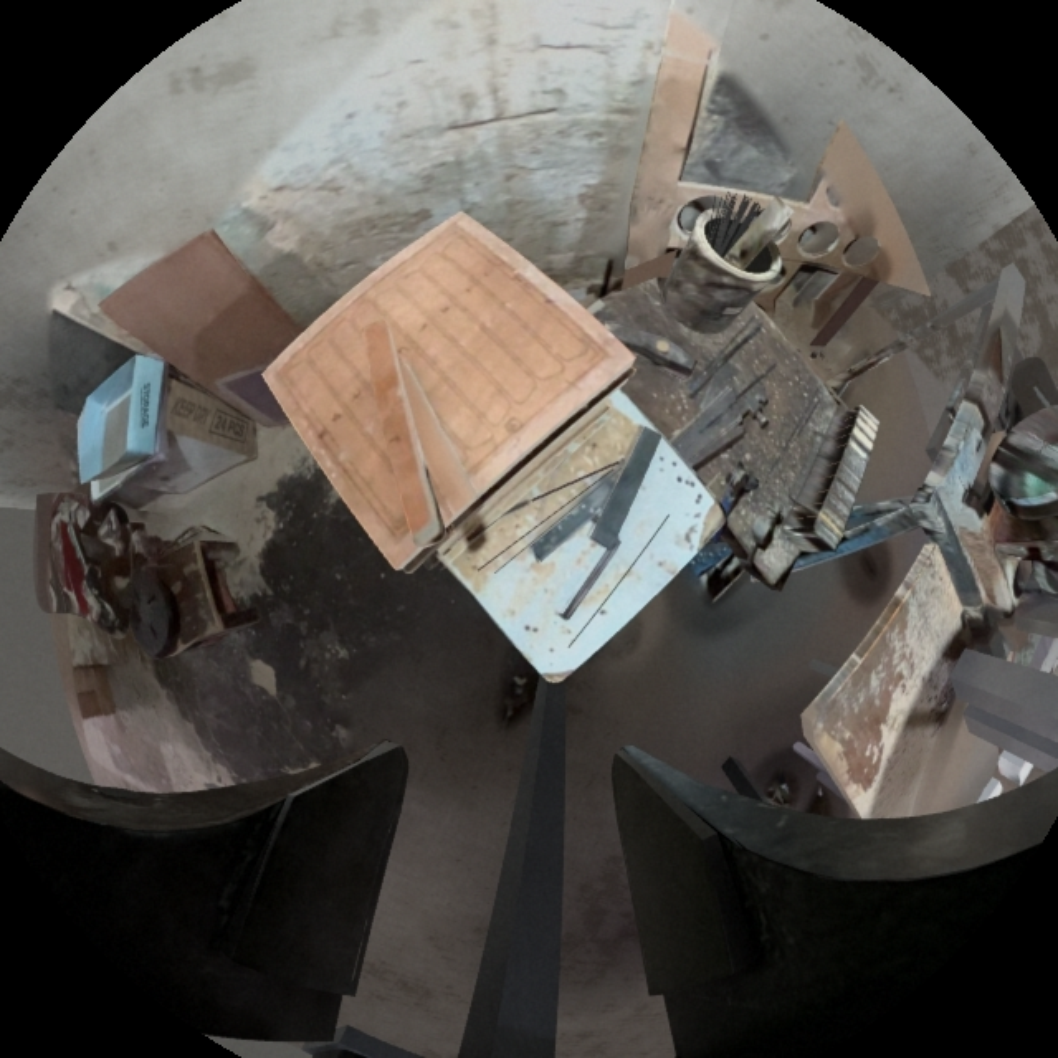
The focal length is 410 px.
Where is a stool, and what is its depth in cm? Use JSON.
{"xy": [531, 592], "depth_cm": 42.1}
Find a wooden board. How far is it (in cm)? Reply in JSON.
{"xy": [491, 405], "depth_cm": 28.9}
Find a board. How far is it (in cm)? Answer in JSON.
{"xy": [609, 415], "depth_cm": 40.8}
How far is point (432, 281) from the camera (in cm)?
29.8
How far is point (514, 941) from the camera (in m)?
0.186
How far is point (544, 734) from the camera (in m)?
0.537
